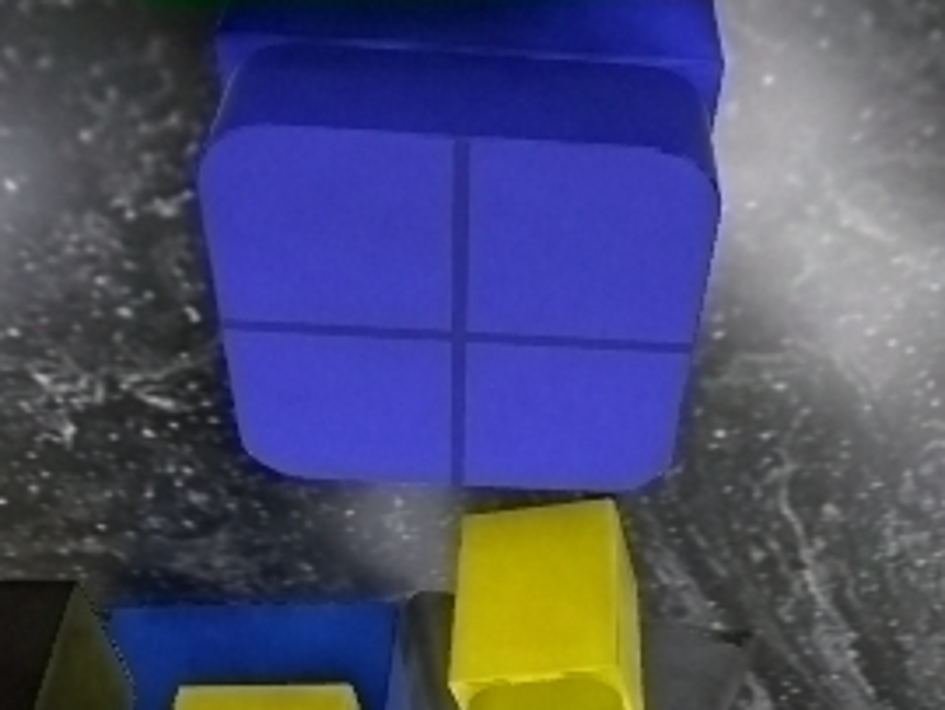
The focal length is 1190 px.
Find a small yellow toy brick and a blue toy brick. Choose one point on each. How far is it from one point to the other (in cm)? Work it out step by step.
Small yellow toy brick: at (579, 666), depth ≈ 20.8 cm
Blue toy brick: at (414, 169), depth ≈ 13.5 cm
Gap across the image ≈ 8.0 cm
Depth gap = 20.8 − 13.5 = 7.3 cm
Straight-line distance = √(gap across the image² + depth gap²) = √(8.0² + 7.3²) = 10.8 cm
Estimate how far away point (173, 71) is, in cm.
16.9
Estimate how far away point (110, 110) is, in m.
0.173
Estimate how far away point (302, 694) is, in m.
0.208
